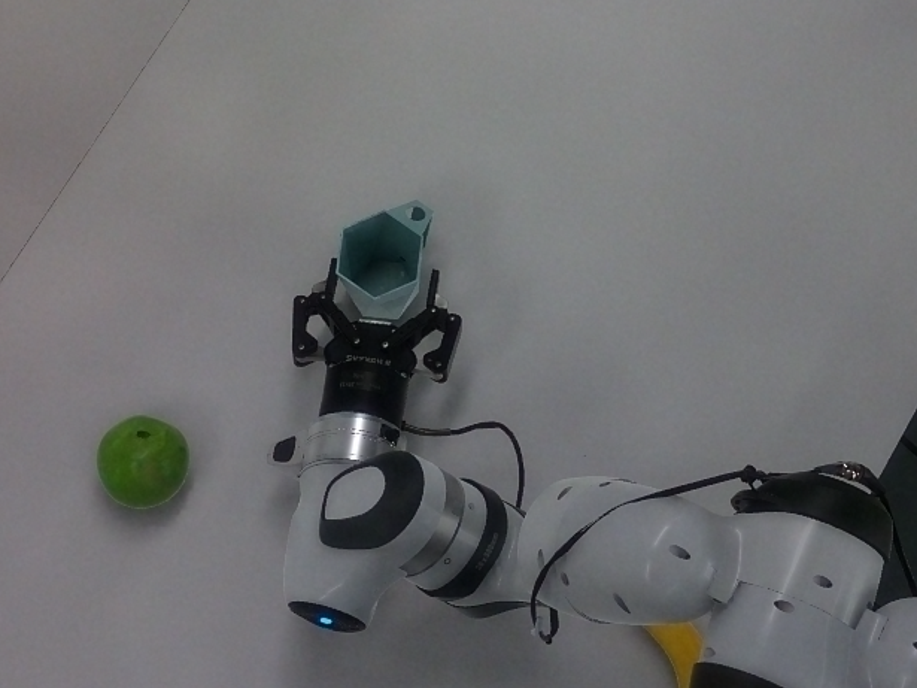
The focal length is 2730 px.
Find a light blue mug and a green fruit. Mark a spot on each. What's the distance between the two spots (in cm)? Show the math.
Light blue mug: at (392, 275), depth ~ 257.3 cm
Green fruit: at (145, 454), depth ~ 244.3 cm
Gap across the image ~ 26.9 cm
Depth gap = 257.3 - 244.3 = 13.0 cm
Distance = sqrt(gap across the image**2 + depth gap**2) = sqrt(26.9**2 + 13.0**2) = 29.9 cm
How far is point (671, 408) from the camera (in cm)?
253.0
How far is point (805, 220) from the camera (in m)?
2.590
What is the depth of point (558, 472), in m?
2.511
